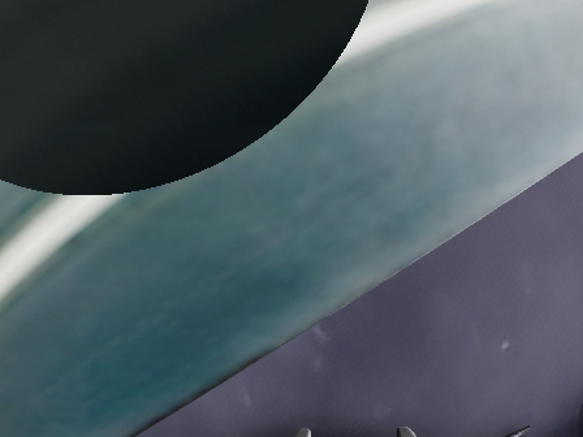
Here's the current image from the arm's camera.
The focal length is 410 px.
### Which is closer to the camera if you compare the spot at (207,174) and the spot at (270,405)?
the spot at (207,174)

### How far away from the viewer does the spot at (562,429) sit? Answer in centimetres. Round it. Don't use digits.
nine centimetres

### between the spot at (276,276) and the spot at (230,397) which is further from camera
the spot at (230,397)

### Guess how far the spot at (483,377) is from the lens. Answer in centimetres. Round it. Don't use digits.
ten centimetres

